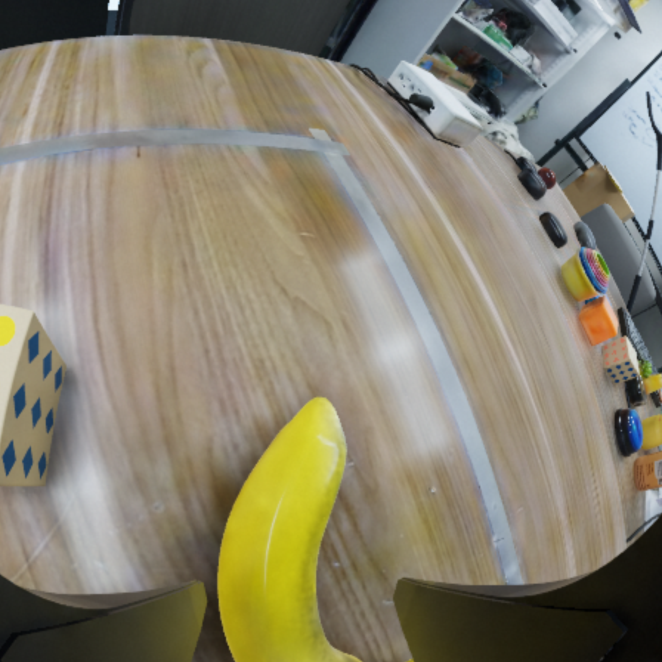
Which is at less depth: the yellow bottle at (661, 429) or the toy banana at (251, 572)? the toy banana
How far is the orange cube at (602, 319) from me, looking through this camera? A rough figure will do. 48cm
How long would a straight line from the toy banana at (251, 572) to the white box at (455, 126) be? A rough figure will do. 49cm
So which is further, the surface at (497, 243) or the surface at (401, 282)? the surface at (497, 243)
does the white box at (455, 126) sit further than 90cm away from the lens no
